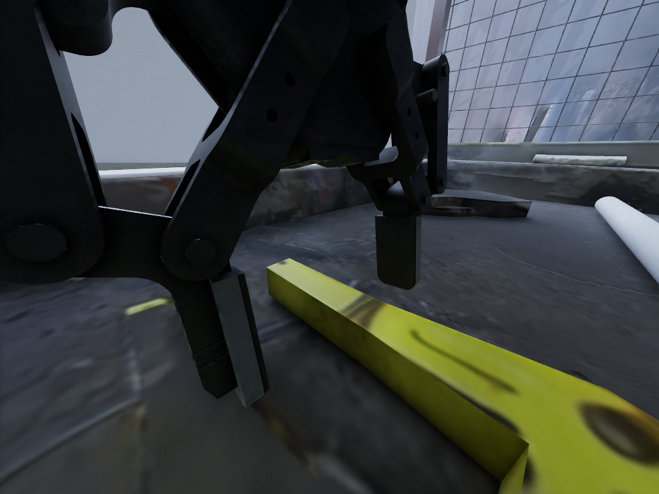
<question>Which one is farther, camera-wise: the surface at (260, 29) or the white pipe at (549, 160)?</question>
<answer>white pipe at (549, 160)</answer>
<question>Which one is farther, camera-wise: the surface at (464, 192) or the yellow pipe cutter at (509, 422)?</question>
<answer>surface at (464, 192)</answer>
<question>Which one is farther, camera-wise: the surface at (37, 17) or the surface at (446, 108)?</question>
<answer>surface at (446, 108)</answer>
